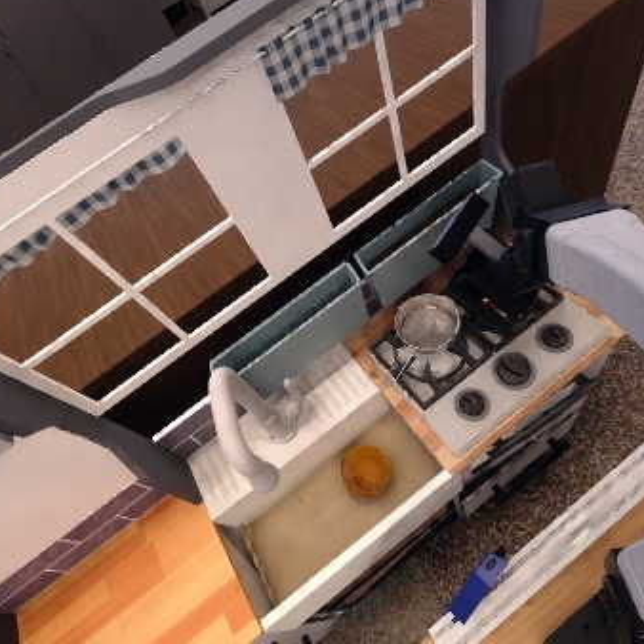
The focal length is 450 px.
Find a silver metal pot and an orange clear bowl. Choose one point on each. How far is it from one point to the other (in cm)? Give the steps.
Silver metal pot: pixel (435, 321), depth: about 70.4 cm
Orange clear bowl: pixel (366, 483), depth: about 72.5 cm
Difference across the image: about 28.4 cm
Depth difference = 72.5 - 70.4 = 2.1 cm
Straight-line distance = sqrt(difference across the image^2 + depth difference^2) = sqrt(28.4^2 + 2.1^2) = 28.5 cm
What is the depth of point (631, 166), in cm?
140.8
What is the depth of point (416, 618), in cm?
96.8
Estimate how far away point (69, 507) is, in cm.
60.1
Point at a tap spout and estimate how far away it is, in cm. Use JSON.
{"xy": [252, 469], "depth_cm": 48.5}
